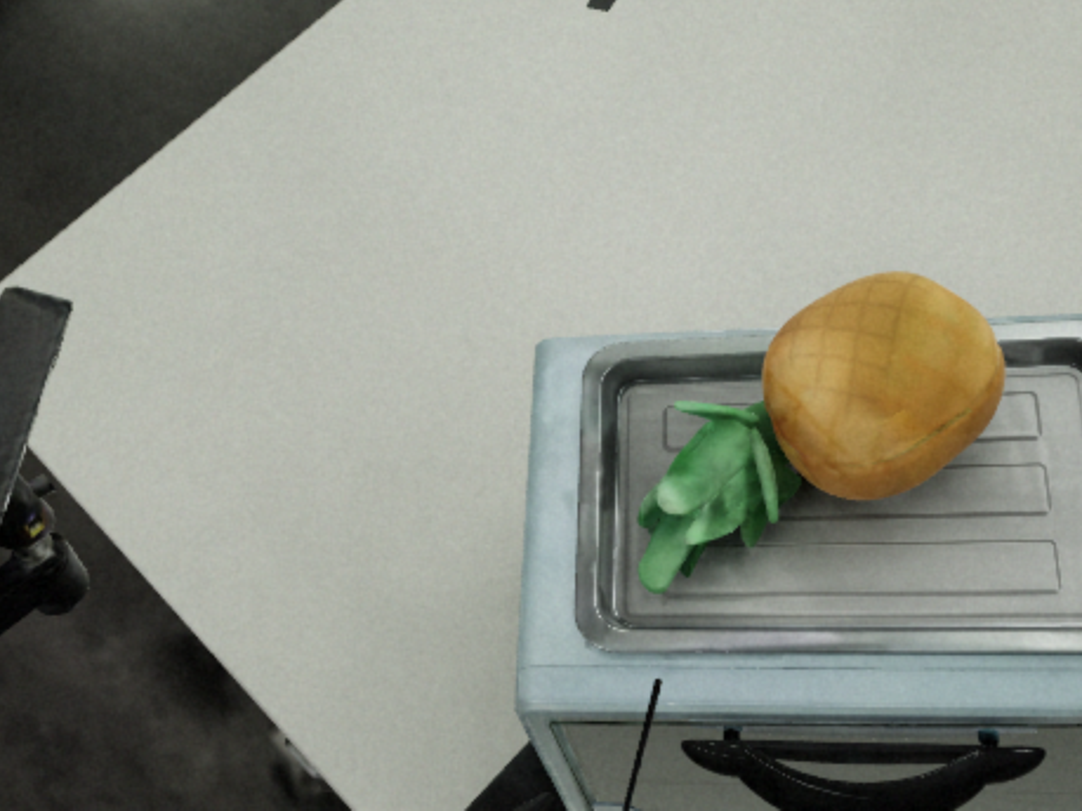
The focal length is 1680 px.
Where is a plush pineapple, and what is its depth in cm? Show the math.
Position in the image: (887, 378)
Edge pixels: (641, 505), (992, 329)
Span in pixels = √((992 - 641)² + (505 - 329)²) = 393 px
Real span ≈ 15.5 cm
Depth = focal length × real span / span in pixels = 1680 × 15.5 / 393 = 66.3 cm
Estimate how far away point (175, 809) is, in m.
1.755
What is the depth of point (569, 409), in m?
0.763
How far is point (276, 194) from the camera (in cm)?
115.2
